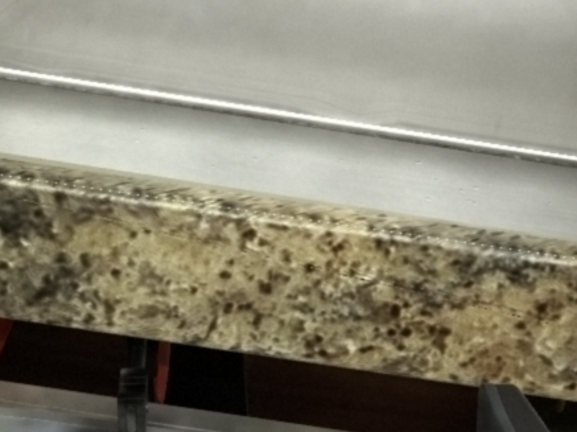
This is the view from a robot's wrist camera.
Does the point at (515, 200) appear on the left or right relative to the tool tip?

right

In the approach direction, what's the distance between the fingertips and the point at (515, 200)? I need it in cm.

roughly 37.7 centimetres

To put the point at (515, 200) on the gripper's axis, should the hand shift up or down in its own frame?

down

